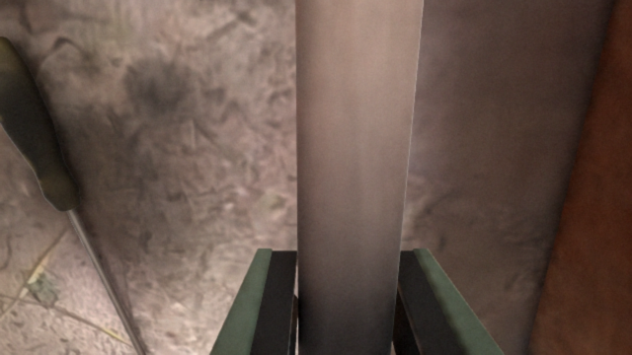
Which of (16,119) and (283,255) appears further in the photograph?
(16,119)

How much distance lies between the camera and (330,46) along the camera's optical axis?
0.183ft

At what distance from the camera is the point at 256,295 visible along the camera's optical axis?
0.256 feet

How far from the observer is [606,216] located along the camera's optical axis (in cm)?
20.4

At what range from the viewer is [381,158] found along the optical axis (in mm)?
62

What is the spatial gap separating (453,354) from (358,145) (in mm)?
46

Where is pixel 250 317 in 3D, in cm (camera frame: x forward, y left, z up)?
(7.2, 1.5, -3.1)

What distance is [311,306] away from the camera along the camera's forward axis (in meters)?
0.08

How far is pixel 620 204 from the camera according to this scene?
19.4cm

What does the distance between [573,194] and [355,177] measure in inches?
9.76

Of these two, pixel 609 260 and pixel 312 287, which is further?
pixel 609 260

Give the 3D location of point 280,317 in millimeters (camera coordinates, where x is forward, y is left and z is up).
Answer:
(73, 8, -32)

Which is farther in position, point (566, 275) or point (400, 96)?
point (566, 275)

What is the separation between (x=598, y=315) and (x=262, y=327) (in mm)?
248

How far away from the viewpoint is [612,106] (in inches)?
7.86

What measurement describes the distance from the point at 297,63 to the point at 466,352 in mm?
66

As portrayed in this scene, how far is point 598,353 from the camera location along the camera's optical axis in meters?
0.21
